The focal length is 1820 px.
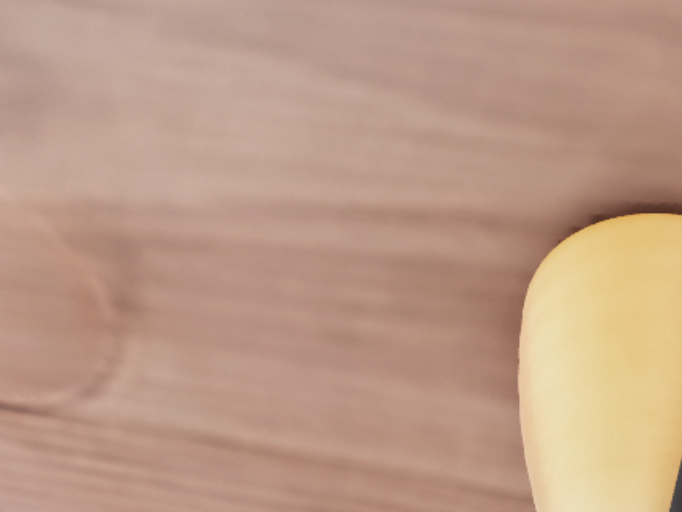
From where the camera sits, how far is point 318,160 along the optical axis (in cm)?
22.7

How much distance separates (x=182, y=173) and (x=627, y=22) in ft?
0.202

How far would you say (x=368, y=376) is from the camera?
24.9 centimetres

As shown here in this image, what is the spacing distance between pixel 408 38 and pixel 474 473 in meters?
0.071

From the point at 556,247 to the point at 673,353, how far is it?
0.026 m

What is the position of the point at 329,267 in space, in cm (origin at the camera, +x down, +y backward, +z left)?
(0.2, -23.8, 0.2)

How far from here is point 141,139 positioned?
0.232 m

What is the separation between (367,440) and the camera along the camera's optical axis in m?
0.257

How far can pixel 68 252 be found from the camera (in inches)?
9.75

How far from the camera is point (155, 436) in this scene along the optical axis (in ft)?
0.876

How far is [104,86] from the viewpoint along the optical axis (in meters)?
0.228

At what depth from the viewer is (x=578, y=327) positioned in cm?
21.0

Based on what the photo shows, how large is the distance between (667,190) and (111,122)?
7.0 centimetres

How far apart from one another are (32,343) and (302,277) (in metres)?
0.046

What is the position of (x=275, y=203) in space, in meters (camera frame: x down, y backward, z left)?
(-0.007, -0.233, 0.008)

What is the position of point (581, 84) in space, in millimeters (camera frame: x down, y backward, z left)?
(-20, -211, -28)

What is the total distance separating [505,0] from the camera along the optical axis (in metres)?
0.207
